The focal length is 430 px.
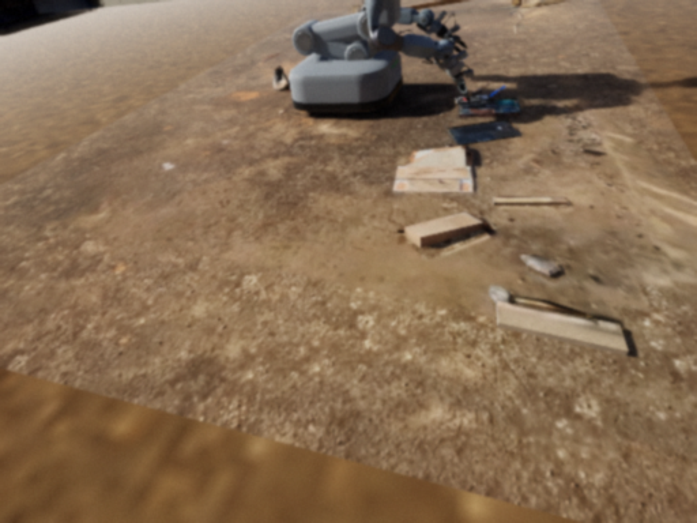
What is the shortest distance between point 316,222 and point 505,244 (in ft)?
2.271

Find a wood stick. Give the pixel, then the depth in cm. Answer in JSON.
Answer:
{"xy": [513, 200], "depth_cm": 160.0}

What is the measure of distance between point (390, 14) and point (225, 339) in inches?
74.47

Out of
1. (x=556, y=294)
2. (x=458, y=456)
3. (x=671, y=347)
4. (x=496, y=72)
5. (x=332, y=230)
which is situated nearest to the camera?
(x=458, y=456)

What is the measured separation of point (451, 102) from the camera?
2483 mm

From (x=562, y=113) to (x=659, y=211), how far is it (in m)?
0.925

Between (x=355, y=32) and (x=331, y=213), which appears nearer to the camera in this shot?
(x=331, y=213)

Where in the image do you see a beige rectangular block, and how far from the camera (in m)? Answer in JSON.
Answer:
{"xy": [432, 226], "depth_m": 1.488}

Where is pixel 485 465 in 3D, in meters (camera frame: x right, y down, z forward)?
(0.280, 0.417, 0.881)

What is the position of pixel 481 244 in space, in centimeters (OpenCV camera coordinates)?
(44.4, -5.7, 144.1)

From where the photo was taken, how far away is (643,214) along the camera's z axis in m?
1.466

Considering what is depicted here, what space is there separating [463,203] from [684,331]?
0.801m

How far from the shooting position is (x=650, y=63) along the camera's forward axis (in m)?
2.614

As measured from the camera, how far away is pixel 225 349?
1.208m

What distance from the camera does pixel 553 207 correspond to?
1.558m

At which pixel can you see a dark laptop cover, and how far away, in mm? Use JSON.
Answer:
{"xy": [477, 132], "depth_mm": 2122}

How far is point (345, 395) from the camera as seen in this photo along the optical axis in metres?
1.047

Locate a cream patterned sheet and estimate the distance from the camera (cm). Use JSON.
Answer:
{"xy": [439, 185], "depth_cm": 176.3}

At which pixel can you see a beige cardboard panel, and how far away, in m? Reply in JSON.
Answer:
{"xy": [403, 172], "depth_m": 1.882}

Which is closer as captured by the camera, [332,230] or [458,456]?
[458,456]

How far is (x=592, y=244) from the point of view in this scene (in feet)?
4.513

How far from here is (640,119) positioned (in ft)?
6.681
